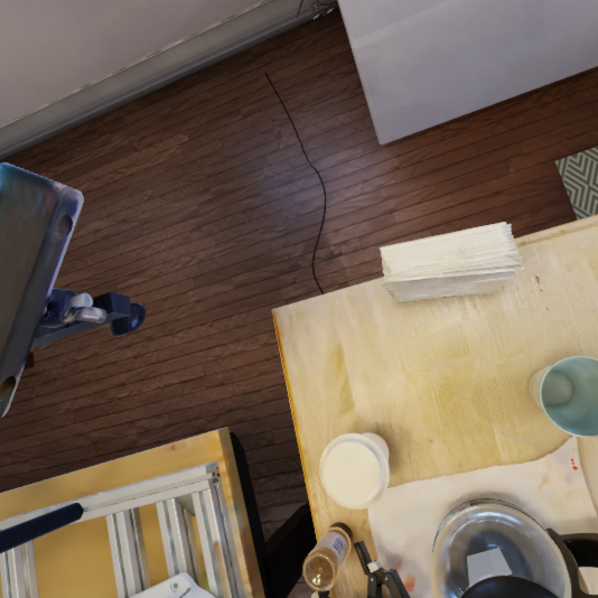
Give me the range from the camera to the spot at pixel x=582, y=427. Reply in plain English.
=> From the viewpoint of this photo, the spot at pixel x=582, y=427 is 15.3 inches away.
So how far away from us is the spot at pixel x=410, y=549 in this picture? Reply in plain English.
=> The spot at pixel x=410, y=549 is at a depth of 20.4 inches.
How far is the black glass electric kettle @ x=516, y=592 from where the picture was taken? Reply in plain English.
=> The distance between the lens and the black glass electric kettle @ x=516, y=592 is 11.8 inches.
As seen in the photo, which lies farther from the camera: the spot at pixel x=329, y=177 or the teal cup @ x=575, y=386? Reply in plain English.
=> Of the two, the spot at pixel x=329, y=177 and the teal cup @ x=575, y=386, the farther is the spot at pixel x=329, y=177.
